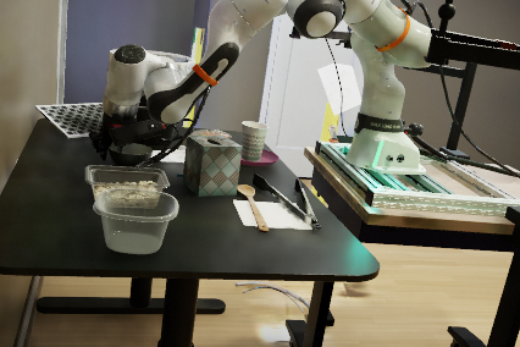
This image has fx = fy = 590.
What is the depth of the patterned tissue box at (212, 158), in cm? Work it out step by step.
Real size ≈ 16.5 cm
Edge pixels: (209, 195), (215, 135)
Size in pixels = √((215 - 209)² + (195 - 135)²) = 60 px
Distance = focal length × real size / size in pixels = 590 × 16.5 / 60 = 162.2 cm
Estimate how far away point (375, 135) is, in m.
1.584
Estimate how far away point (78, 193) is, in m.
1.409
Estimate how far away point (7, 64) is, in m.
1.391
